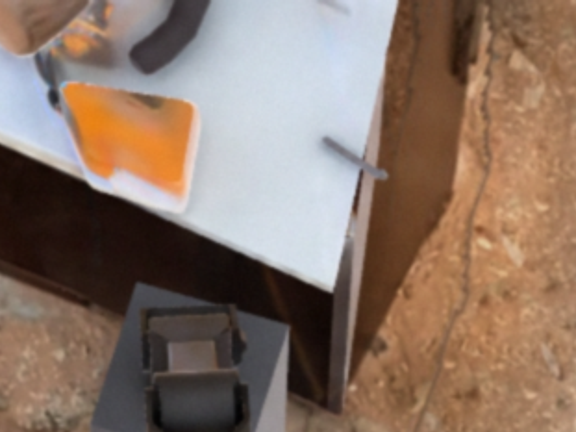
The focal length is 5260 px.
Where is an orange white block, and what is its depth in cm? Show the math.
Position in the image: (106, 132)
Endpoints: (72, 138), (194, 158)
Apparent size = √((194 − 72)² + (158 − 138)²) = 124 px
True size ≈ 11.8 cm
Depth = focal length × true size / apparent size = 5260 × 11.8 / 124 = 500.5 cm
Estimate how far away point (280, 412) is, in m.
4.784
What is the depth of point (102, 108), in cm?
499.5
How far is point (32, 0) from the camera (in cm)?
501.1
